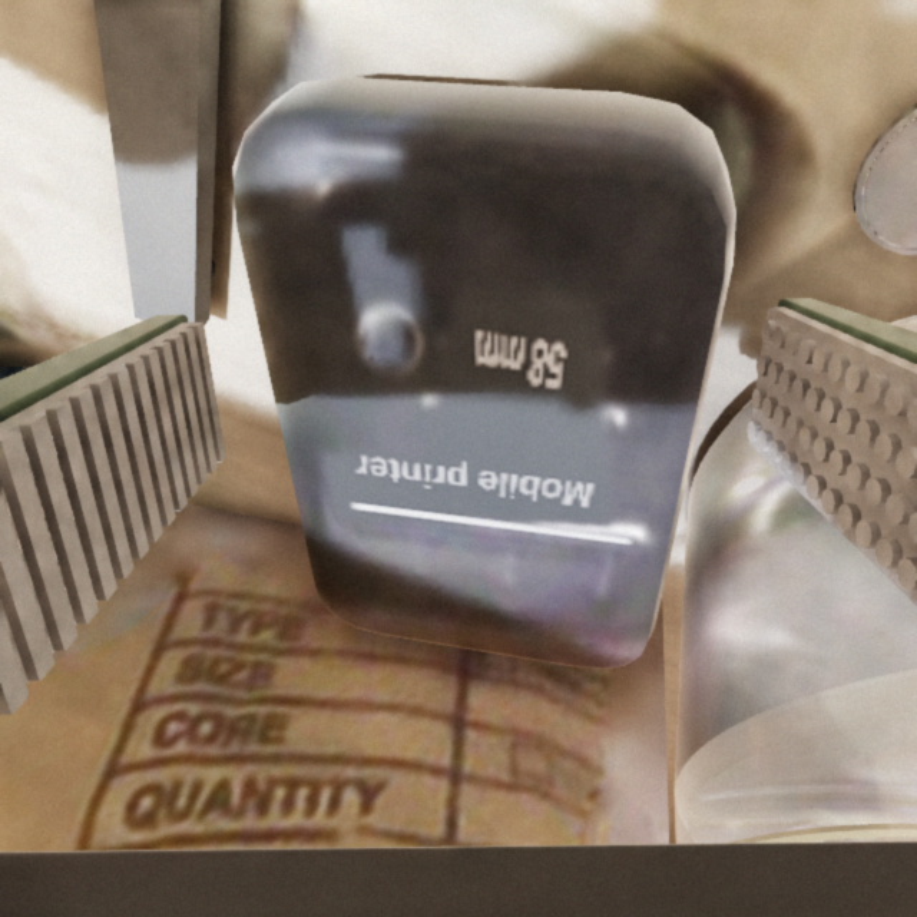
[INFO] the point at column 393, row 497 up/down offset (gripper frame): down by 0.030m
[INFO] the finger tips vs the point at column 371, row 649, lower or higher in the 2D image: higher
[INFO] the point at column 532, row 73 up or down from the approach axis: up
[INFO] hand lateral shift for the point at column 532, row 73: right by 0.008m
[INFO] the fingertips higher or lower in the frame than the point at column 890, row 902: higher
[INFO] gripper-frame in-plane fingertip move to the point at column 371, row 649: left by 0.028m; down by 0.090m
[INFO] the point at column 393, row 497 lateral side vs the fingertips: left
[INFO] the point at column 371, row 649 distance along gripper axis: 0.038m
